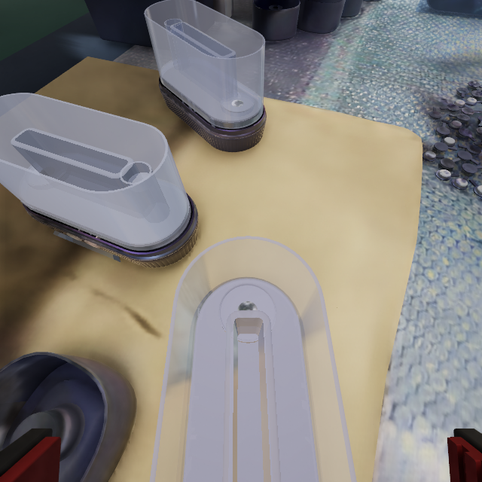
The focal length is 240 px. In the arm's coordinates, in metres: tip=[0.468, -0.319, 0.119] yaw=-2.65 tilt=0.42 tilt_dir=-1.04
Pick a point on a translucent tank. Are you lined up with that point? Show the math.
Translucent tank: pixel (108, 157)
Spot straight below the gripper: (248, 411)
Offset right in the picture ≈ -0.097 m
Offset up in the picture ≈ 0.152 m
Picture right, in the arm's axes = (cos(yaw), sin(yaw)) = (cos(-2.65), sin(-2.65)) = (-0.882, -0.472)
Picture up, in the arm's axes = (-sin(yaw), cos(yaw)) = (0.472, -0.882)
Move = offset right × picture right + offset up × picture up = -0.097 × (-0.882, -0.472) + 0.152 × (0.472, -0.882) = (0.157, -0.088) m
New position = tip + move = (0.468, -0.319) + (0.157, -0.088) = (0.625, -0.407) m
Distance to move = √(0.157² + (-0.088)²) = 0.180 m
Lined up (within 0.02 m)? 0.180 ≥ 0.02, so no
